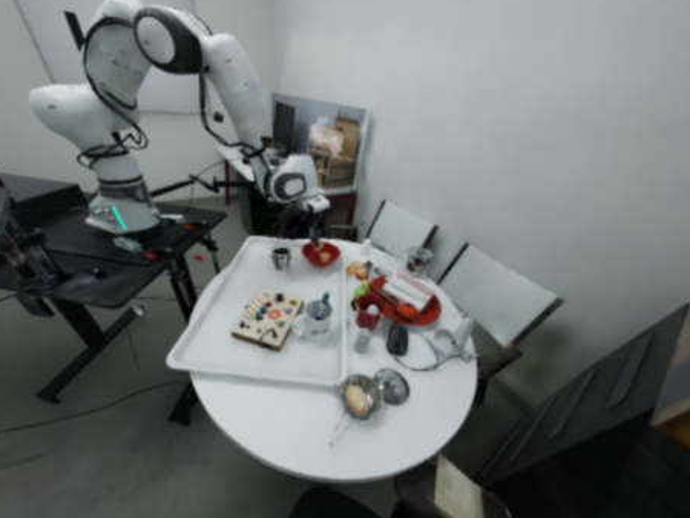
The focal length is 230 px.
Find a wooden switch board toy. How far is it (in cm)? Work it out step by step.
Position in the image: (250, 322)
Edges: (253, 344), (280, 291)
Apparent size = √((280 - 253)² + (344 - 291)²) = 59 px
Real size ≈ 18.4 cm
Depth = focal length × real size / apparent size = 230 × 18.4 / 59 = 71.7 cm
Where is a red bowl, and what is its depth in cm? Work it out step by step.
Position in the image: (331, 250)
Edges: (303, 254), (340, 254)
Apparent size = 340 - 303 = 37 px
Real size ≈ 15.7 cm
Depth = focal length × real size / apparent size = 230 × 15.7 / 37 = 97.6 cm
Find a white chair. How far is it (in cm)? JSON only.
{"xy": [491, 307], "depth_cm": 110.4}
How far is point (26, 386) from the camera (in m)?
1.17
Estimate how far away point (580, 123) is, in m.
0.86
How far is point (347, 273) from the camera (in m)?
0.93
